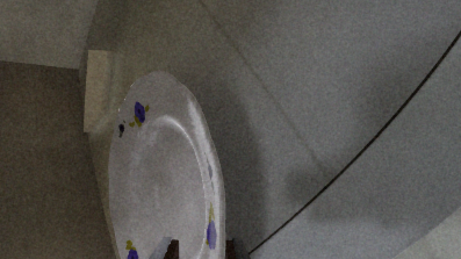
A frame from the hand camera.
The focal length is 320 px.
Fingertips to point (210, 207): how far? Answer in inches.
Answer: The gap is 2 in.
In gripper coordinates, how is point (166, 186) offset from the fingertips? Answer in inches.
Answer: About 1 in to the left, 0 in up and 6 in forward.
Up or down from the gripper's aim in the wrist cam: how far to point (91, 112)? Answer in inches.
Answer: Shift 3 in up to line up.
